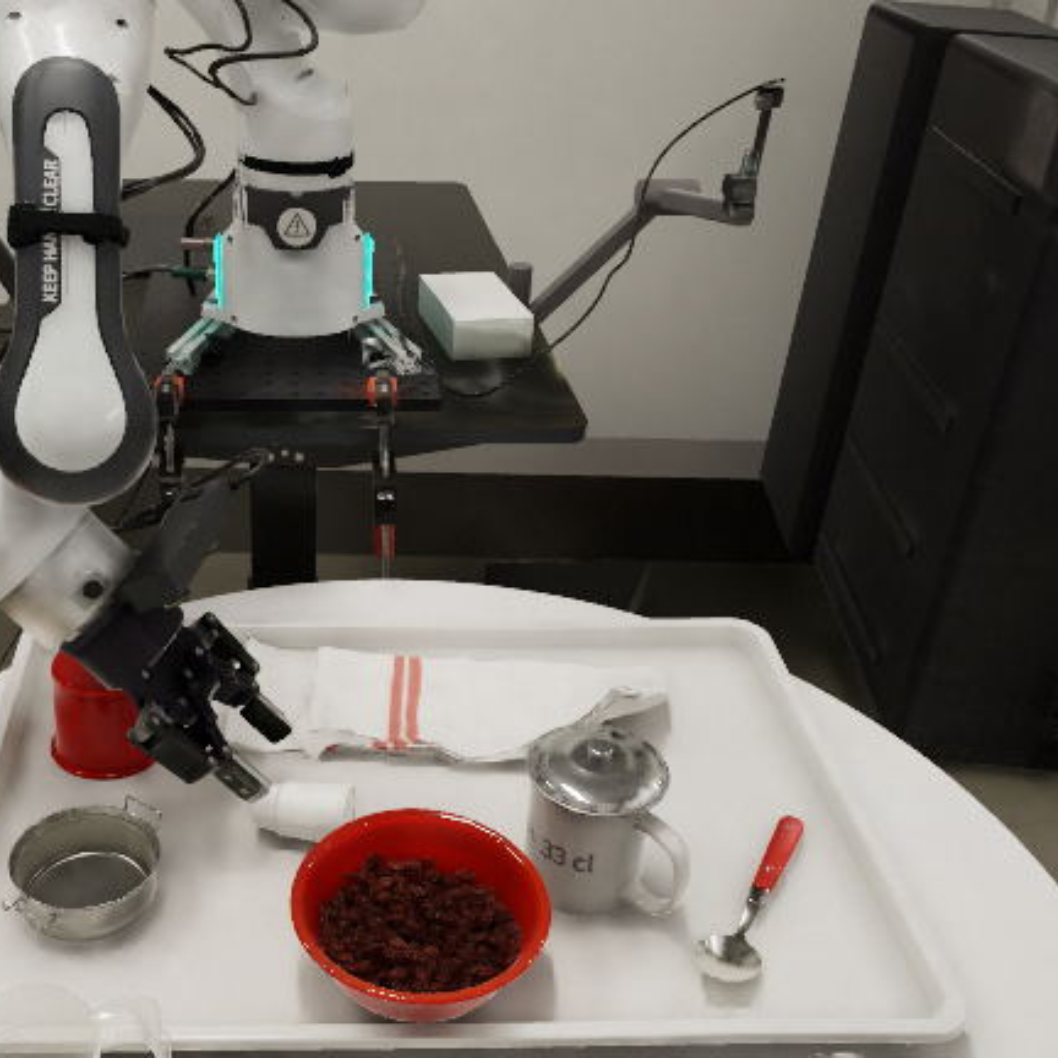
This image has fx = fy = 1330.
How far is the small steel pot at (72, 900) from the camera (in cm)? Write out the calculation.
Physical size: about 10.0 cm
Opposite edges: (7, 863), (156, 873)
Size in the image = sqrt((156 - 7)^2 + (873 - 863)^2) = 149 px
Distance = focal length * physical size / size in the image = 1330 * 10.0 / 149 = 89.3 cm
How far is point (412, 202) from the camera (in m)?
1.925
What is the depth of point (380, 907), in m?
0.867
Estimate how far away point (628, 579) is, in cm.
255.2
